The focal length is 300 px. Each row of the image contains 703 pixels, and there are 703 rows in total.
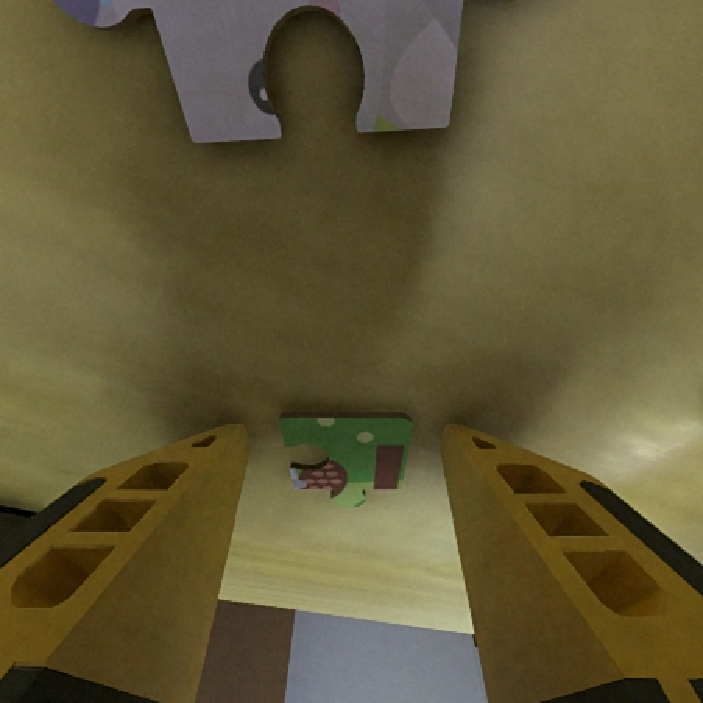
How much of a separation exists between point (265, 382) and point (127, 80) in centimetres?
6.5

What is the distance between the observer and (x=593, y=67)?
0.152 feet

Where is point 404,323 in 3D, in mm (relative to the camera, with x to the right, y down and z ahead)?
(13, -7, 74)

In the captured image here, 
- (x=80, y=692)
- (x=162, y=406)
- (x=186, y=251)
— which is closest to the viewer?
(x=80, y=692)

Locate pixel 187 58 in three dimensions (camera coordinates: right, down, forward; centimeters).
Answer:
(-2.4, -4.2, 4.4)

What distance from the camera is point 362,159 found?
5.4 cm

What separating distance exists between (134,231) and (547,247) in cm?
8.5

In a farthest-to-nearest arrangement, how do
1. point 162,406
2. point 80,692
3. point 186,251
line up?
point 162,406, point 186,251, point 80,692

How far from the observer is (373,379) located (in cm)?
8.5

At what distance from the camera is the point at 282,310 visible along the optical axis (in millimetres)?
72

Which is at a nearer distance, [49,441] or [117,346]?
[117,346]

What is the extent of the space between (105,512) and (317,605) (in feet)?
0.706

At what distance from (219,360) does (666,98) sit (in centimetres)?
10.2

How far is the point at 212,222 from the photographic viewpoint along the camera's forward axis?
6.0 centimetres

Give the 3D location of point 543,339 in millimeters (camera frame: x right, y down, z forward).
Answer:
(49, -3, 77)

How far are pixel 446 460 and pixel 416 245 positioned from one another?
0.067m

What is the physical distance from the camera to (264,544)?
0.153m

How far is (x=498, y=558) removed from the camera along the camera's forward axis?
0.210 ft

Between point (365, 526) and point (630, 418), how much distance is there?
11.1 centimetres

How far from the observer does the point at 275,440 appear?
102 mm

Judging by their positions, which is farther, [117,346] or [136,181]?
[117,346]

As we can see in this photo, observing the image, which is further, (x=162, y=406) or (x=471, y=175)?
(x=162, y=406)

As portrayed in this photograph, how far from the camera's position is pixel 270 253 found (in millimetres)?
64
